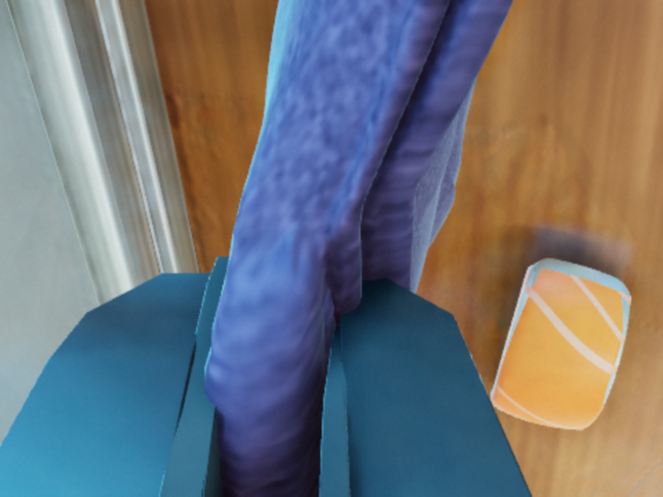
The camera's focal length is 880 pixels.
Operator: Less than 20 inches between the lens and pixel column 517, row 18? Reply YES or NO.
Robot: YES
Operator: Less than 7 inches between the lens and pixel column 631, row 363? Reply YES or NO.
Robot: NO
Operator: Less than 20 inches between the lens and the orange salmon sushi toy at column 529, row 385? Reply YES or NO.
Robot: YES
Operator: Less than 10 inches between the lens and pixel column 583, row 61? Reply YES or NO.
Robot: YES
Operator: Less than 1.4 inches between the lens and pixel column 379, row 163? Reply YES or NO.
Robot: NO
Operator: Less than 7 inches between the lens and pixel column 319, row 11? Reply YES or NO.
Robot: YES
